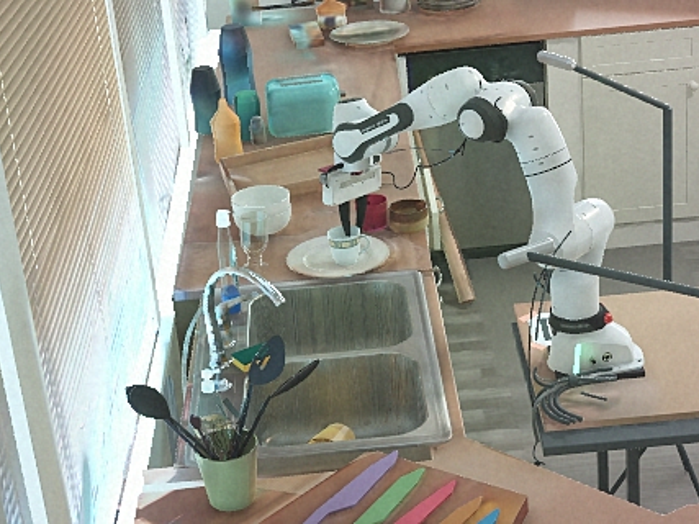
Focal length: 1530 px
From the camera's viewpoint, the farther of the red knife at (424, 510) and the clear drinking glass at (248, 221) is the clear drinking glass.
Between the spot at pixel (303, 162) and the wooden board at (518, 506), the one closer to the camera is the wooden board at (518, 506).
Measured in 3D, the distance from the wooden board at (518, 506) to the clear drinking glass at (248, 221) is 137 centimeters.
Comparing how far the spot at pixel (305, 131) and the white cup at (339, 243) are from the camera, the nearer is the white cup at (339, 243).
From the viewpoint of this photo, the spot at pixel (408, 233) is 405 centimeters away.
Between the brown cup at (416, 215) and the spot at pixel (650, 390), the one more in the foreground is the spot at pixel (650, 390).
